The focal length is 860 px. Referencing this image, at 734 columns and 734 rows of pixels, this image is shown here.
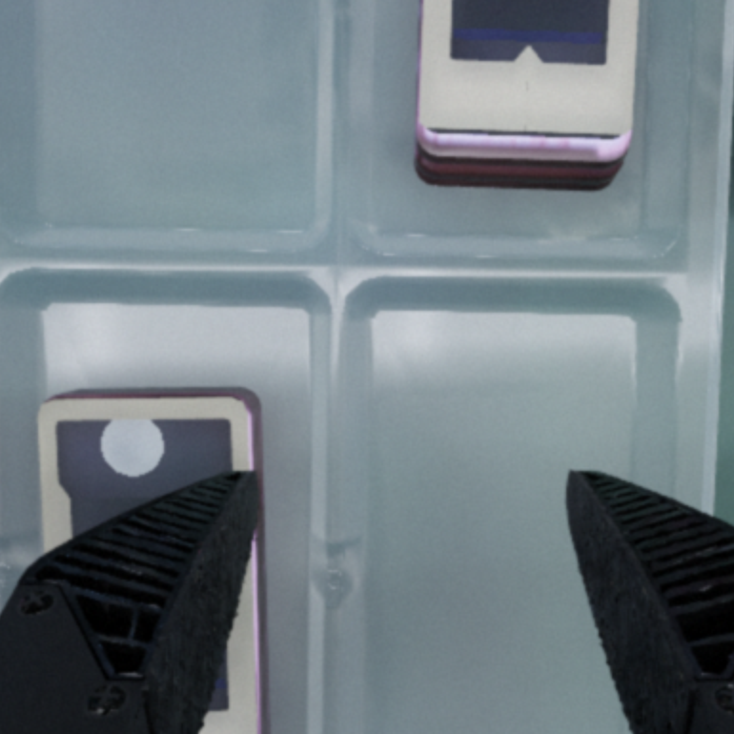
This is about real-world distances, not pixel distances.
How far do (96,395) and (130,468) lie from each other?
0.019 meters

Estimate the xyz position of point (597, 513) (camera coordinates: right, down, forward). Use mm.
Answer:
(41, 26, 153)

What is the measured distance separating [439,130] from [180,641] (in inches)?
5.32

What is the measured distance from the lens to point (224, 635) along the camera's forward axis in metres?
0.152

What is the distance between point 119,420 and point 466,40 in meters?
0.124

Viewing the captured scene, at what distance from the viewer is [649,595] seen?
0.415 ft

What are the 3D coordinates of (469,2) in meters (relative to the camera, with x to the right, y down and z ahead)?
(0.025, -0.087, 0.207)

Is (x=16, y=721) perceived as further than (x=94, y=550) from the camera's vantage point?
No

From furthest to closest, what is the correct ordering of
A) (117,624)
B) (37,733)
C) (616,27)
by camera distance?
(616,27) → (117,624) → (37,733)

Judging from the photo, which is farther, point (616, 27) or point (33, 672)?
point (616, 27)

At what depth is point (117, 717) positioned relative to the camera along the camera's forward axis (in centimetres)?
10.8

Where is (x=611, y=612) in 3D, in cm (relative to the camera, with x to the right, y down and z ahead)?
(4.2, 4.2, 14.6)

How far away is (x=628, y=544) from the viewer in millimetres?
139

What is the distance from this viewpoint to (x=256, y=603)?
0.704 ft

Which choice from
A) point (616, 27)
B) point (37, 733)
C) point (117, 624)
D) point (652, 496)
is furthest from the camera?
point (616, 27)

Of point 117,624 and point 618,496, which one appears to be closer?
point 117,624

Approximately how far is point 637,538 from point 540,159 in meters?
0.103

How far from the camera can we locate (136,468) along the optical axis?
0.213 m

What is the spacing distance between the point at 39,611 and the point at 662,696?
0.090 meters

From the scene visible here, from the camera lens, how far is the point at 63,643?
120mm

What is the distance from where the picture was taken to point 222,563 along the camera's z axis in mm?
149

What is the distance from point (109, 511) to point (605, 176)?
148mm

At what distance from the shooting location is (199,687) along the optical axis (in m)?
0.137
